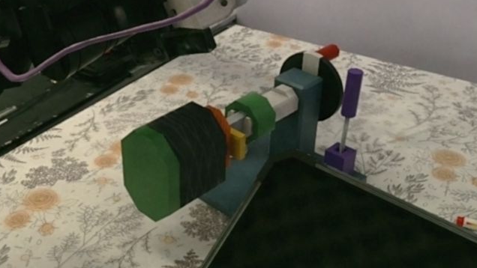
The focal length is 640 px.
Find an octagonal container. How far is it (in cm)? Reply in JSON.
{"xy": [158, 176], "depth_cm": 59.5}
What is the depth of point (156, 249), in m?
0.664
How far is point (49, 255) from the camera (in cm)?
65.8
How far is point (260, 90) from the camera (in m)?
0.981
